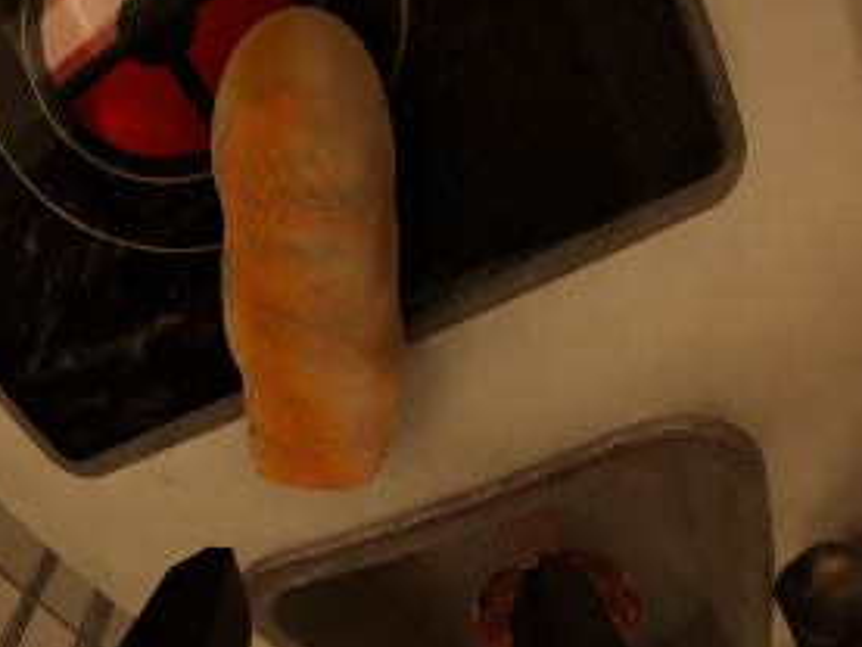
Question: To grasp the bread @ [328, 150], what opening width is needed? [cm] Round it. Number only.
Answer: 3

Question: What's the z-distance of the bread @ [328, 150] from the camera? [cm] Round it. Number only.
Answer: 8

